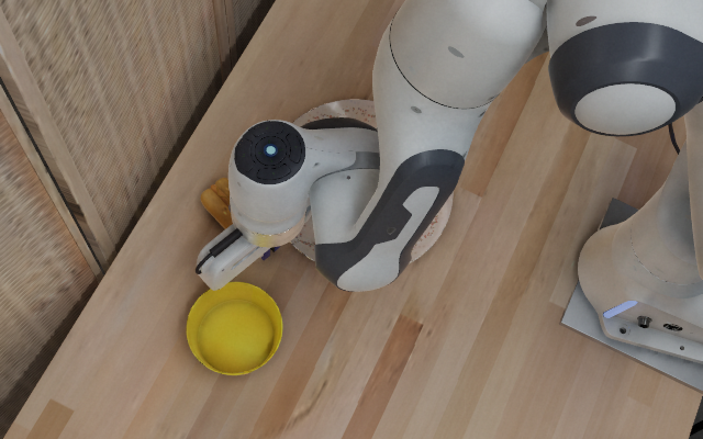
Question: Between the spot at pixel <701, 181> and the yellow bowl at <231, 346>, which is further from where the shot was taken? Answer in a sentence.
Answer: In terms of distance to the camera, between the yellow bowl at <231, 346> and the spot at pixel <701, 181> the larger belongs to the yellow bowl at <231, 346>.

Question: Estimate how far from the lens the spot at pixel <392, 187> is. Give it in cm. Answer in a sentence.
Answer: From the viewpoint of this photo, the spot at pixel <392, 187> is 81.8cm away.

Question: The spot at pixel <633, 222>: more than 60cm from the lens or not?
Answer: yes

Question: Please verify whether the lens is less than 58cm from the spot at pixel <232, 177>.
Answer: no

